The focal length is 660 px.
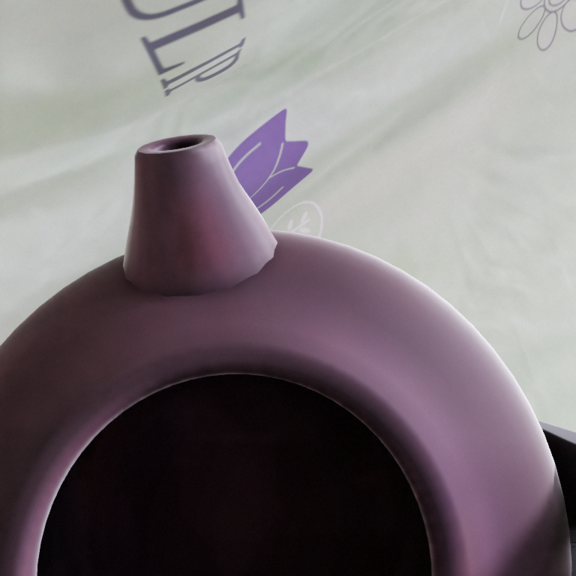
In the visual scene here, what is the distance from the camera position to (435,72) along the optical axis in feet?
1.988

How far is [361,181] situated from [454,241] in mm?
114

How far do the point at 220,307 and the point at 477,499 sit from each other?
0.032m

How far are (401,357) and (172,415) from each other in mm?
55

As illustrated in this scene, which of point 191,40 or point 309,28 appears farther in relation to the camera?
point 309,28

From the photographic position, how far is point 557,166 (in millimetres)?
687

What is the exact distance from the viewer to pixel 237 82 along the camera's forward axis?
1.382ft

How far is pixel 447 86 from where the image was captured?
64.3cm

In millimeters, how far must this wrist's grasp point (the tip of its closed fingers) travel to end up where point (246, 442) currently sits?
10

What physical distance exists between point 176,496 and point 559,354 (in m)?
0.595

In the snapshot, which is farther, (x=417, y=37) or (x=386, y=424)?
(x=417, y=37)

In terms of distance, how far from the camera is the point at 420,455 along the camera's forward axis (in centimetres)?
6.4

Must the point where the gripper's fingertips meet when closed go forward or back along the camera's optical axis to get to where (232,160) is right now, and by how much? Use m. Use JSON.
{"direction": "forward", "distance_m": 0.414}

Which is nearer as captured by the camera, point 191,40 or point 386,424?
point 386,424

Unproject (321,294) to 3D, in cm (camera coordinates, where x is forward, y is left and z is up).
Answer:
(7.2, -0.4, -0.1)

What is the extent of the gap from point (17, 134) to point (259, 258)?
26.1cm

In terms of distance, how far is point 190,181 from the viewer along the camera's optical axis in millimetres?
68

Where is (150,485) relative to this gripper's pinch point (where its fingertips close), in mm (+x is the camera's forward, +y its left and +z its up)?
(8, 17, -6)

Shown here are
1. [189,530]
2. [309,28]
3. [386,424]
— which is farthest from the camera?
[309,28]

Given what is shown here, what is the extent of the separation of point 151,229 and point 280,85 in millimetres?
417

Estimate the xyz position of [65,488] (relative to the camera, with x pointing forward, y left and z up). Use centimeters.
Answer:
(10.7, 3.6, -3.3)

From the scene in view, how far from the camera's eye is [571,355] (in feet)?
2.078

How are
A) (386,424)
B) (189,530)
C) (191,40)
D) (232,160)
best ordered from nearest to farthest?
(386,424) < (189,530) < (191,40) < (232,160)

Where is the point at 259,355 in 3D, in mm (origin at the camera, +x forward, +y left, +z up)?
(66, 3, -7)

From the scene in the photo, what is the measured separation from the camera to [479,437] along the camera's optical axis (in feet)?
0.224

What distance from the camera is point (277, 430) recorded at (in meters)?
0.112

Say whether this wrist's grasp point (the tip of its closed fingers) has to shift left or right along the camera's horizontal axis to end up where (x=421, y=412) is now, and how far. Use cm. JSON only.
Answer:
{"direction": "right", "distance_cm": 1.9}
